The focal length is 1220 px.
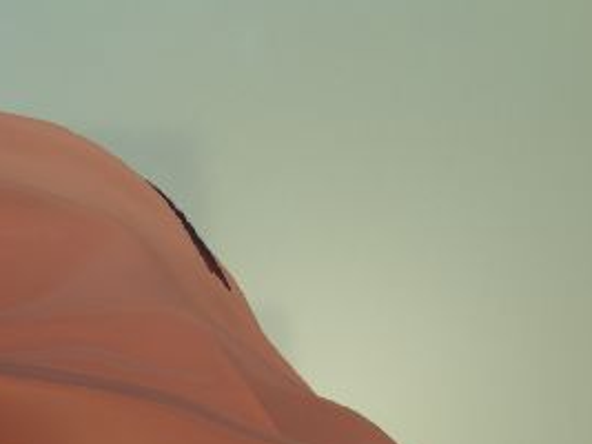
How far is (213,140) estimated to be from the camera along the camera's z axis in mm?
283

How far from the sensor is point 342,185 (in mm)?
282

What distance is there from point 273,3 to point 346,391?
3.96 inches

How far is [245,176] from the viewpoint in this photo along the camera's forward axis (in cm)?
28.0

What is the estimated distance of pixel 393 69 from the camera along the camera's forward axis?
298 mm

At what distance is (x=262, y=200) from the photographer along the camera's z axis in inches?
10.93

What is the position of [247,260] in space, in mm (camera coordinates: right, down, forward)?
(-11, 8, 270)

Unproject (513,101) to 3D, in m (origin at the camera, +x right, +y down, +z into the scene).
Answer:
(0.050, -0.028, 0.298)

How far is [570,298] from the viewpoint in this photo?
0.276 m

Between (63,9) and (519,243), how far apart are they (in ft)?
0.394

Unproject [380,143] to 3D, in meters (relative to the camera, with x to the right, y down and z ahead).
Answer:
(0.019, -0.018, 0.288)

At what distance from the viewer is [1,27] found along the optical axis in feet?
0.954

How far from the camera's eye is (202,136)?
0.930 feet

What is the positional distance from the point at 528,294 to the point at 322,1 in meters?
0.087

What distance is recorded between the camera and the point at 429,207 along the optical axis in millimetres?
282
